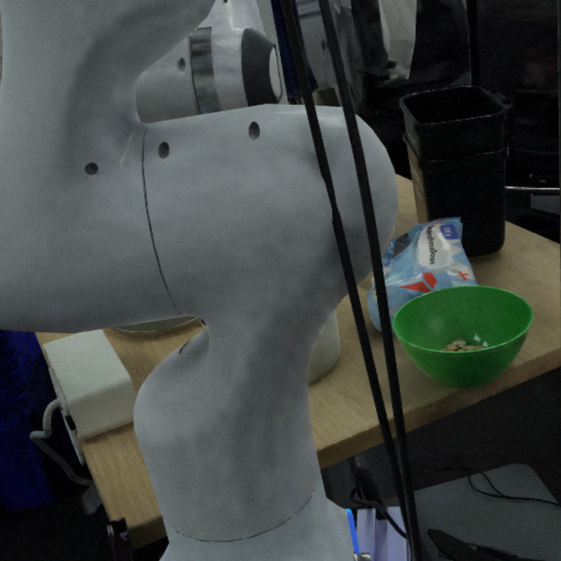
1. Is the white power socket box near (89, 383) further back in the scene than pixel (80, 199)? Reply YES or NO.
YES
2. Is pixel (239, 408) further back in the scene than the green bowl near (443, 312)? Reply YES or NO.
NO
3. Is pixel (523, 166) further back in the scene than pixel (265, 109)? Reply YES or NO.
YES
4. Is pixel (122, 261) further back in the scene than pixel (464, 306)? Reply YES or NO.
NO
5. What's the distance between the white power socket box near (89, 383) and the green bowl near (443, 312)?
roughly 428 mm
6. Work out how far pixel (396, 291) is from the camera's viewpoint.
roughly 1046 mm
